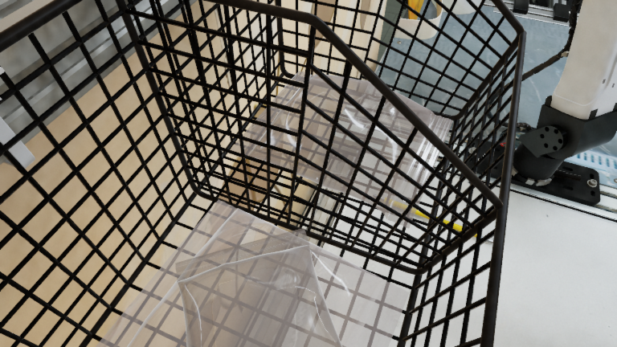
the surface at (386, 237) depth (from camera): 6.8 inches.
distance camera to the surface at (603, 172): 24.0 inches.
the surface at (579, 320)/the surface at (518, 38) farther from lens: The surface at (579, 320).
